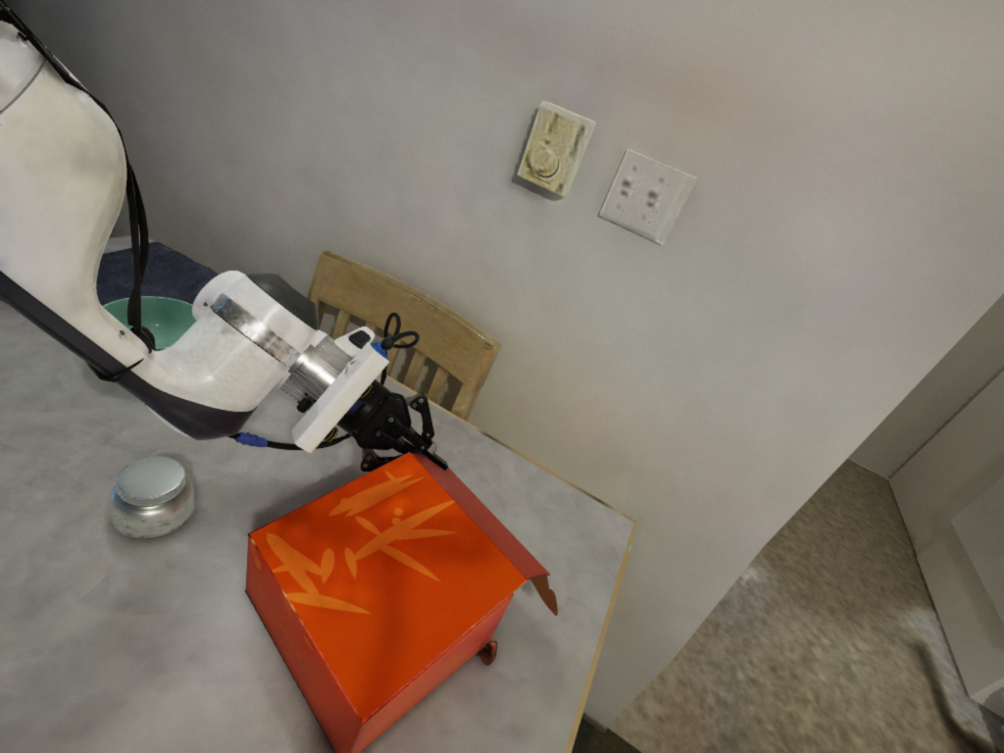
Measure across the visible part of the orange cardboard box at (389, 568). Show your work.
True size: about 23.3 cm
Endpoints: (343, 485), (449, 676)
Size in pixels = sqrt((449 - 343)^2 + (676 - 485)^2) = 218 px
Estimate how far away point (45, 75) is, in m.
0.292
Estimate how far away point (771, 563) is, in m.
2.025
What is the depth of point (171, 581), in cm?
53.4
